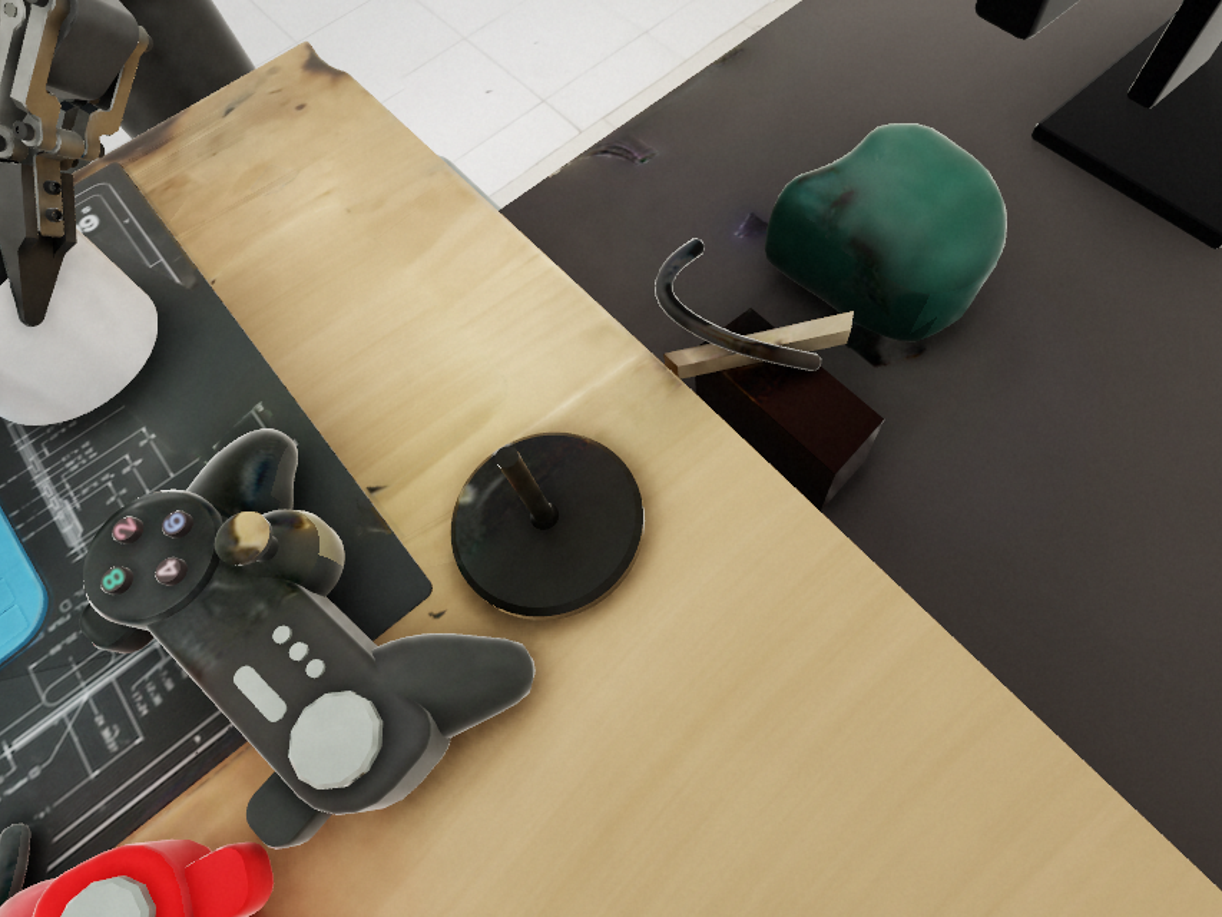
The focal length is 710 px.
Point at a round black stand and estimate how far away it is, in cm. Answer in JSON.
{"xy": [509, 516], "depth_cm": 29.3}
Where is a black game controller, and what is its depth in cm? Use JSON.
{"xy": [198, 569], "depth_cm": 25.4}
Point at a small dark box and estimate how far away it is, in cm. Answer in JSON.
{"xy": [791, 413], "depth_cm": 35.5}
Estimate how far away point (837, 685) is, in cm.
26.9
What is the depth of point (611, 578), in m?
0.281
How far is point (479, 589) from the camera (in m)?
0.283
